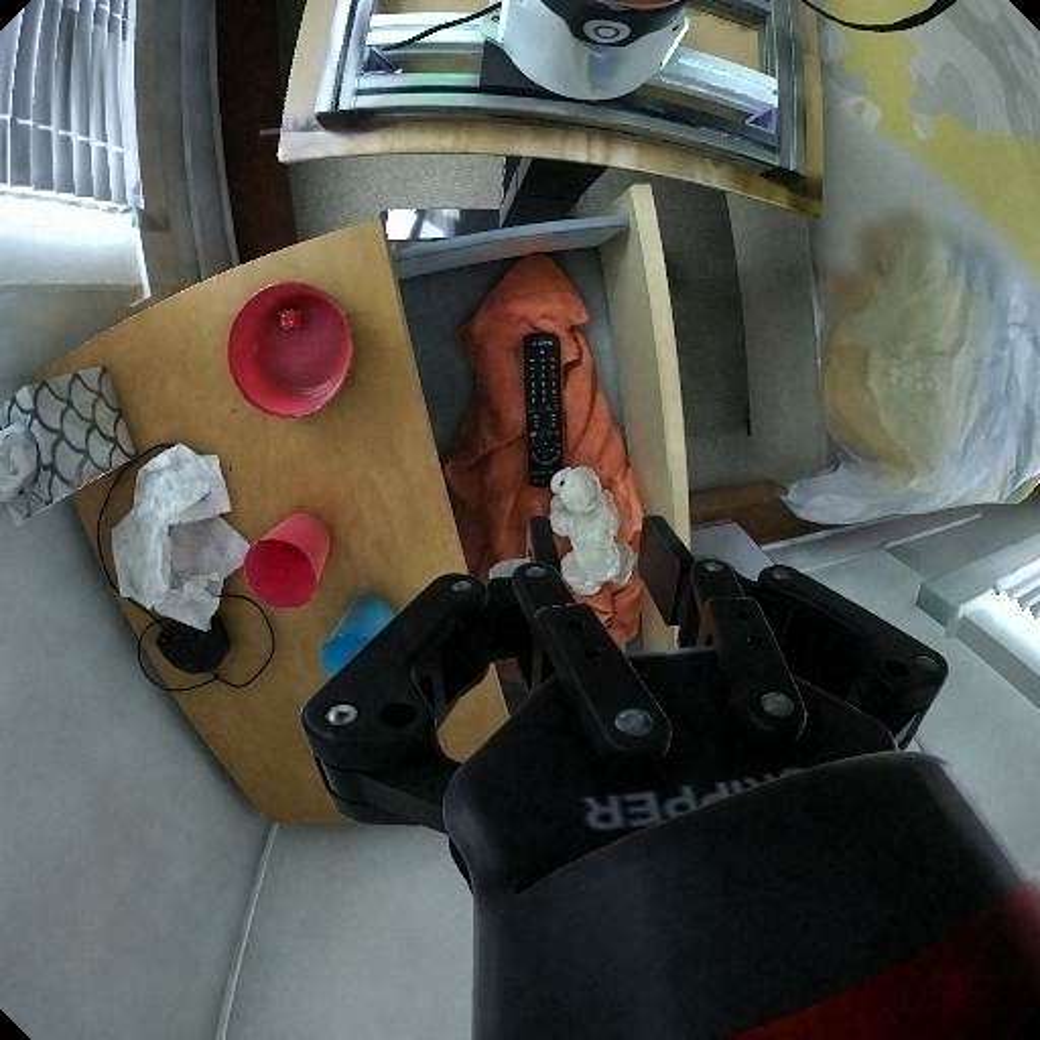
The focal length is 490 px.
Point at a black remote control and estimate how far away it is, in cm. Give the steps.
Pixel: (541, 370)
Endpoints: (540, 331), (546, 487)
Size in pixels = √((546 − 540)² + (487 − 331)²) = 156 px
Actual size ≈ 21.5 cm
Distance from the camera = focal length × actual size ÷ size in pixels = 490 × 21.5 ÷ 156 = 67.5 cm
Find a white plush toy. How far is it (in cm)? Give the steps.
Pixel: (583, 573)
Endpoints: (572, 469), (603, 583)
Size in pixels = √((603 − 572)² + (583 − 469)²) = 118 px
Actual size ≈ 16.0 cm
Distance from the camera = focal length × actual size ÷ size in pixels = 490 × 16.0 ÷ 118 = 66.4 cm
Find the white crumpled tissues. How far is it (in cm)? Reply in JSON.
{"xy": [189, 551], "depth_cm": 46.4}
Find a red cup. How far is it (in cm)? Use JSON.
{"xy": [271, 559], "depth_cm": 46.3}
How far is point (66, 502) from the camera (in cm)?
46.3
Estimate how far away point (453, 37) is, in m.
0.301
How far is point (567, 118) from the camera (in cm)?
35.2
